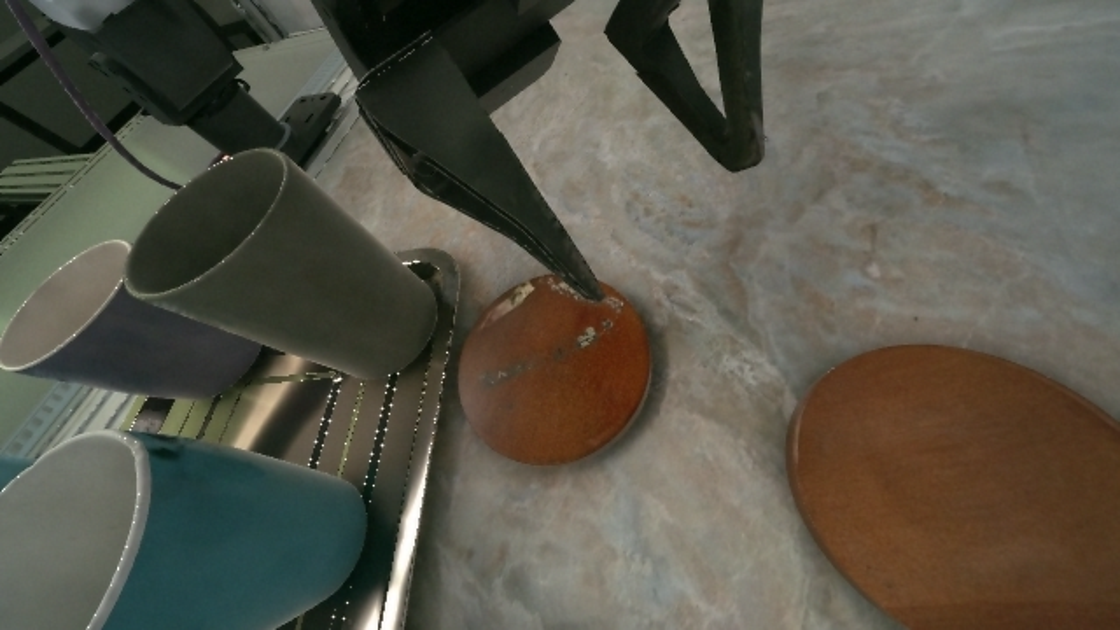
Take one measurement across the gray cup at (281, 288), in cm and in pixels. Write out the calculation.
True span: about 7.9 cm
Edges: (261, 344), (318, 185)
Span in pixels = sqrt((318 - 261)^2 + (344 - 185)^2) = 169 px
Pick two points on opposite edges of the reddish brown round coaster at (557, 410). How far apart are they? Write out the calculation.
True span: about 10.7 cm
Edges: (458, 370), (650, 370)
Span in pixels = 650 - 458 = 192 px
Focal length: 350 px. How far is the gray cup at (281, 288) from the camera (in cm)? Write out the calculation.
Distance from the camera = focal length * true span / span in pixels = 350 * 7.9 / 169 = 16.4 cm
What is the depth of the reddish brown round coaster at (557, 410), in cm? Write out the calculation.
Distance from the camera = focal length * true span / span in pixels = 350 * 10.7 / 192 = 19.5 cm
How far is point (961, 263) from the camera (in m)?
0.170
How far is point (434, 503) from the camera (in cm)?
18.5
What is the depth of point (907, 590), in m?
0.119
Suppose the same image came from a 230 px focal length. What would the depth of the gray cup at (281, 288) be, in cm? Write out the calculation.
Distance from the camera = focal length * true span / span in pixels = 230 * 7.9 / 169 = 10.8 cm
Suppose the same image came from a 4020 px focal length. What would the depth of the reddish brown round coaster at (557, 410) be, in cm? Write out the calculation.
Distance from the camera = focal length * true span / span in pixels = 4020 * 10.7 / 192 = 224.0 cm
